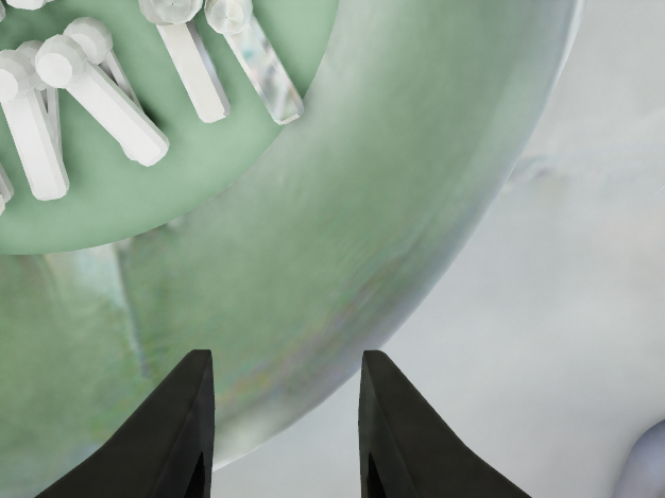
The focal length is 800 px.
The spot at pixel (467, 1) — depth, in cm? Roughly is fine. about 21 cm
Is the separation between the spot at pixel (337, 95) and the camera under 40 cm? Yes or no? yes
depth of the spot at pixel (188, 491)
Answer in cm. Roughly is fine. about 11 cm
I wonder if the spot at pixel (615, 474) is further away from the camera than the spot at pixel (292, 299). Yes or no? yes
Distance, the spot at pixel (467, 1) to the spot at pixel (292, 299), in cm? Roughly is fine. about 10 cm
What's the distance to the spot at pixel (313, 224) from the camera position, in cm? Roughly is fine. about 25 cm
distance from the spot at pixel (337, 95) to the spot at pixel (405, 106), in cm? Roughly is fine. about 3 cm
